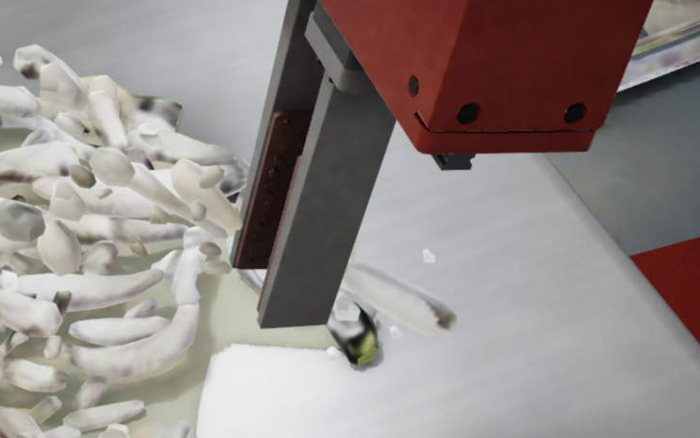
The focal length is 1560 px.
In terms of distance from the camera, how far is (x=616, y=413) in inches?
21.01

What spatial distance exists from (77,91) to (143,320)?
0.175 meters

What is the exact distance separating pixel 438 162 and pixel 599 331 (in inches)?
9.82

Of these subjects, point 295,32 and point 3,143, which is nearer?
point 295,32

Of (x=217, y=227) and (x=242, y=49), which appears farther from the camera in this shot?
(x=242, y=49)

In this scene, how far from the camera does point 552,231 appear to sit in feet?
1.965

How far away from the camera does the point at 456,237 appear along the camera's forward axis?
1.965 feet

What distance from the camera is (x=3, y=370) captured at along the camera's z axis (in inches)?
20.51

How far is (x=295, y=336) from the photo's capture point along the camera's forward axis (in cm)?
56.3

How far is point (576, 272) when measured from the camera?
0.583 m

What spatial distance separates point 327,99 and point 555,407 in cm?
19.3

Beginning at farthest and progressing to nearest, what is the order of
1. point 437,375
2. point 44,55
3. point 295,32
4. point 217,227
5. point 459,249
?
point 44,55 → point 459,249 → point 437,375 → point 217,227 → point 295,32

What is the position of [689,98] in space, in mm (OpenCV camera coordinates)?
(388, -137, 1782)

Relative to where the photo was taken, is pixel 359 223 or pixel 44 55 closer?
pixel 359 223

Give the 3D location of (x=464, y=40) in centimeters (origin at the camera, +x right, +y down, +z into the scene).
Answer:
(2.2, -3.5, 30.5)

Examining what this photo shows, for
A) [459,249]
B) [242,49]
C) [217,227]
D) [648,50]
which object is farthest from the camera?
[648,50]

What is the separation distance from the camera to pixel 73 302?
55.8cm

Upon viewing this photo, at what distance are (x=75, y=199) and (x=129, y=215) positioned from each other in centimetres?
18.2

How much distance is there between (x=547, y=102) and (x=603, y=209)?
135.3cm

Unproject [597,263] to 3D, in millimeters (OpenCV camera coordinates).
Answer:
(93, 17, 585)

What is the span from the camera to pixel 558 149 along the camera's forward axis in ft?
1.092

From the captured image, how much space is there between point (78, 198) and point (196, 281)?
17.2 cm

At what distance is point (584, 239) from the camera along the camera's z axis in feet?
1.953
